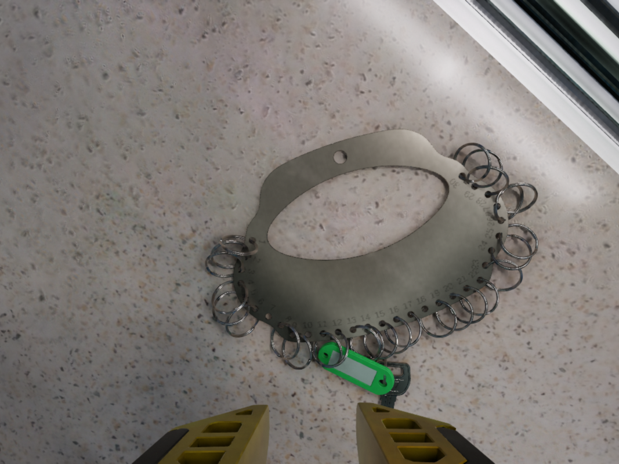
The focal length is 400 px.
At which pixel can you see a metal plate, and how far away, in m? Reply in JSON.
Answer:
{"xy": [401, 281], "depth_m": 0.246}

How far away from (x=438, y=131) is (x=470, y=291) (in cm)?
9.8

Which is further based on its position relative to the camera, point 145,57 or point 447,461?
point 145,57

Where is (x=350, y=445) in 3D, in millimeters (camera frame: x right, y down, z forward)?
(28, 142, 268)

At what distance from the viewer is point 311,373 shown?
0.261 m

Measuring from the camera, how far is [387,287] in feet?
0.809

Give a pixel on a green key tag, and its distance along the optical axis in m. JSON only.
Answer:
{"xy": [348, 370], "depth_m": 0.251}

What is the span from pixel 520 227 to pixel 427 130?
0.081 m

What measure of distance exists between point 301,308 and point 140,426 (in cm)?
13.6

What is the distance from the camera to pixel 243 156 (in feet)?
0.794

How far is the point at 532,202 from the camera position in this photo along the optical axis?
235 millimetres

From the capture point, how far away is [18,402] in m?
0.268

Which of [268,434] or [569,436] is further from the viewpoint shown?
[569,436]

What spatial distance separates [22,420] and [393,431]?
0.273 meters

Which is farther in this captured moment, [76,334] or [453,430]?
[76,334]

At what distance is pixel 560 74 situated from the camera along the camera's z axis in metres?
0.256

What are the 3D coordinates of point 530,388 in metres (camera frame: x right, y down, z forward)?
(0.144, 0.102, 0.260)

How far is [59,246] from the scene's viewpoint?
25.2 centimetres

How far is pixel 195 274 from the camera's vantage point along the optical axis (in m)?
0.253
